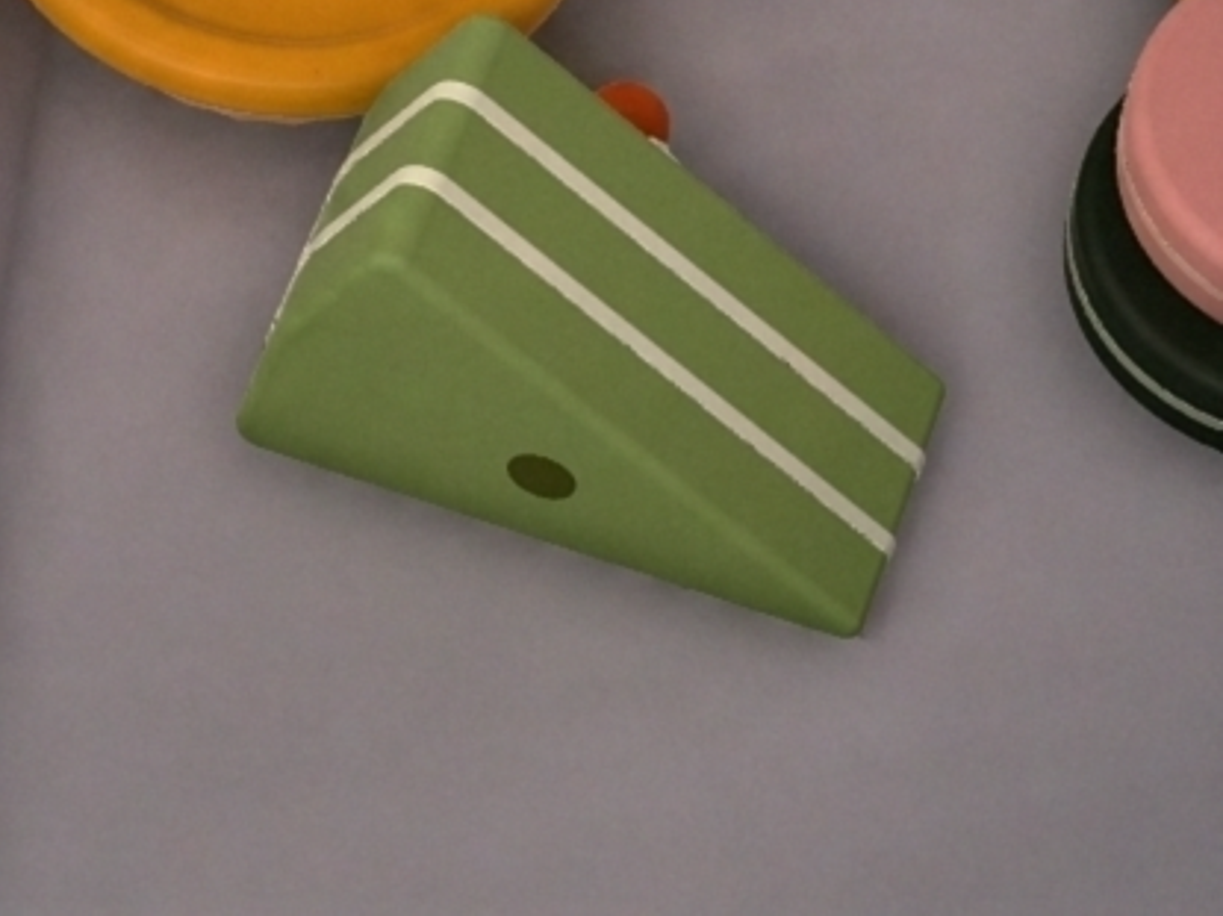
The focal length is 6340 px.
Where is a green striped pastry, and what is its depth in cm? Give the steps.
Position in the image: (517, 334)
Opposite edges: (321, 211), (933, 429)
Apparent span = sqrt((933 - 321)**2 + (429 - 211)**2) = 650 px
Physical span ~ 6.7 cm
Depth = focal length * physical span / apparent span = 6340 * 6.7 / 650 = 65.4 cm
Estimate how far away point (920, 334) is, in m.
0.634
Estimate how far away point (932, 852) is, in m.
0.601
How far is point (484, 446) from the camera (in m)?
0.608
